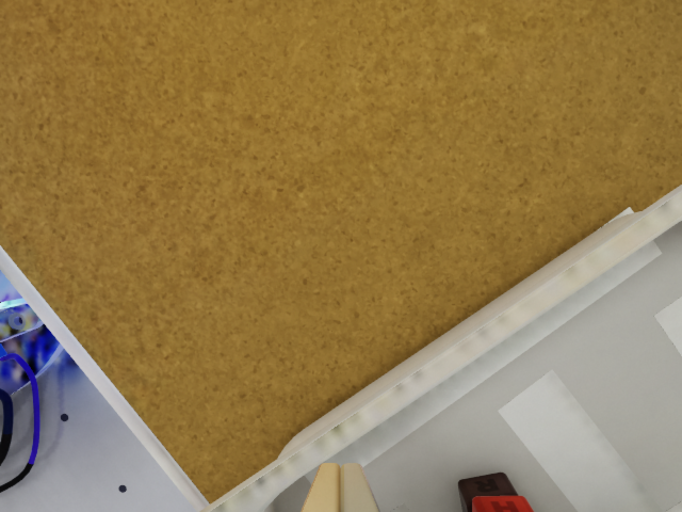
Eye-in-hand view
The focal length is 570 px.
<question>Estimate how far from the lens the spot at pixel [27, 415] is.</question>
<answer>60.6 centimetres</answer>
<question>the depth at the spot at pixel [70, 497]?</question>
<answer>61.4 centimetres</answer>
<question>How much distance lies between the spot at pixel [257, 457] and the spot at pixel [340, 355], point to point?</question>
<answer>9.3 centimetres</answer>
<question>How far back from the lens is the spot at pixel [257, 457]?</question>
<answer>39.8 centimetres</answer>
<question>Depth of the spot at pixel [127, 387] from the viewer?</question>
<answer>39.4 centimetres</answer>
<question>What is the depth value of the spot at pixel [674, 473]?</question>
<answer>39.5 centimetres</answer>
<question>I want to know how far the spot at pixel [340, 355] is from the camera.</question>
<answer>39.1 centimetres</answer>
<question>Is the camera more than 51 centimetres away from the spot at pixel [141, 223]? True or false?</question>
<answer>False</answer>
